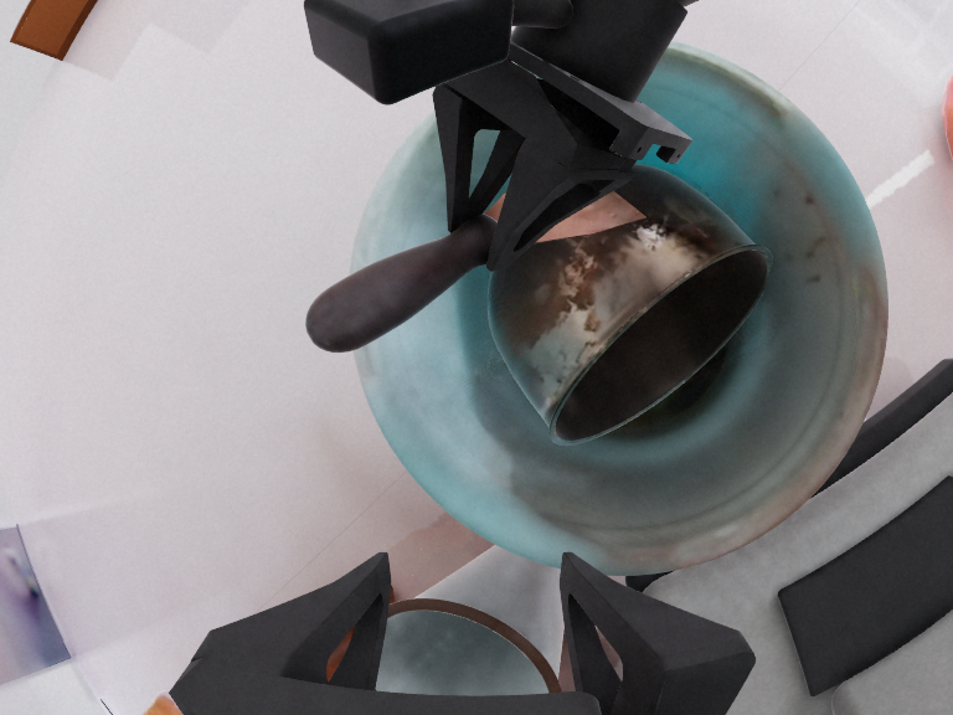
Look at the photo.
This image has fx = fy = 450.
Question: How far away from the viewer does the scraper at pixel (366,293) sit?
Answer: 0.183 m.

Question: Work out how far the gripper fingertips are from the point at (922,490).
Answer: 0.407 m.

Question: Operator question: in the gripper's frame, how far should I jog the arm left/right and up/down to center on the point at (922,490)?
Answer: Right by 0.389 m and down by 0.069 m.

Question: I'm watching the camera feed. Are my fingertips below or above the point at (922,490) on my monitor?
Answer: Below.

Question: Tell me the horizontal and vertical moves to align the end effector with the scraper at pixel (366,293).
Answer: Left by 0.045 m and up by 0.083 m.

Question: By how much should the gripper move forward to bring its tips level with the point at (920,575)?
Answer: 0.065 m.

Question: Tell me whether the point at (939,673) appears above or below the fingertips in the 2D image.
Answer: Below.

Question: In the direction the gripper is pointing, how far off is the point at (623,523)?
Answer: 0.137 m.

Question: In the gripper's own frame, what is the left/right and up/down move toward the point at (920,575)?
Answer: Right by 0.401 m and down by 0.145 m.

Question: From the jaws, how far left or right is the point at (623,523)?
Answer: Right by 0.102 m.

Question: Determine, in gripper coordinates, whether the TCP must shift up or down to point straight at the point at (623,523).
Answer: Down.

